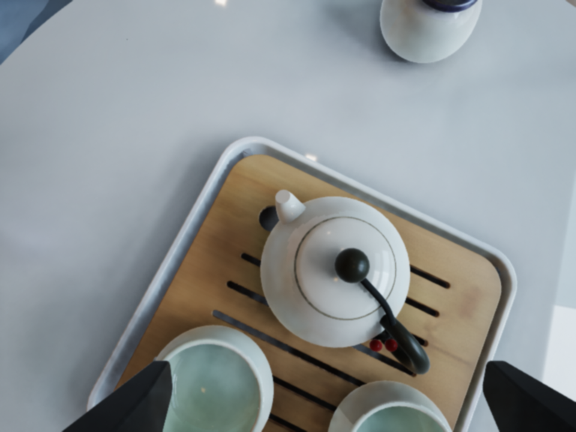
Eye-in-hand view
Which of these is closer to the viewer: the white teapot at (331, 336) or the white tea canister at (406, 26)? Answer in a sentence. Between the white teapot at (331, 336) and the white tea canister at (406, 26), the lens is nearest to the white teapot.
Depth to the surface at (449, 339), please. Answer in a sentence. The distance between the lens and the surface at (449, 339) is 0.23 metres.
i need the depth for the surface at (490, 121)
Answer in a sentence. Seen from the camera, the surface at (490, 121) lies at a depth of 0.29 metres.
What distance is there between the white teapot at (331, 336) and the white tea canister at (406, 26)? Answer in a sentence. The distance of the white teapot at (331, 336) from the white tea canister at (406, 26) is about 0.21 metres.
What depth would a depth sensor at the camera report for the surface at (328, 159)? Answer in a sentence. The distance between the lens and the surface at (328, 159) is 0.27 metres.
